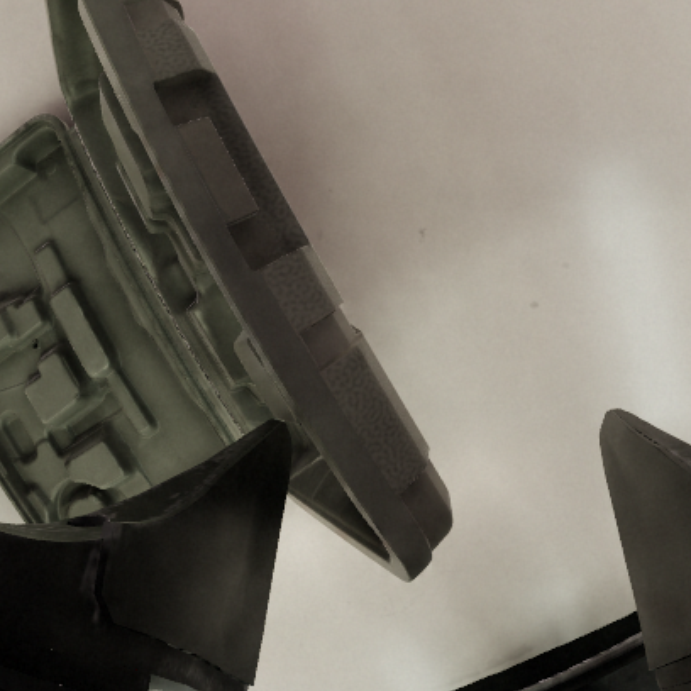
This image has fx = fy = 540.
**How far away from the viewer does the spot at (31, 608) sit?**
5.1cm

**Can you see whether the spot at (414, 495) or the spot at (388, 639) is farther from the camera?**
The spot at (388, 639)

**How far is the spot at (641, 176) from the grey tool container located at (95, 398)?**
28.9cm

**I want to know how far the grey tool container located at (95, 398) is from the camera.**
23.6cm

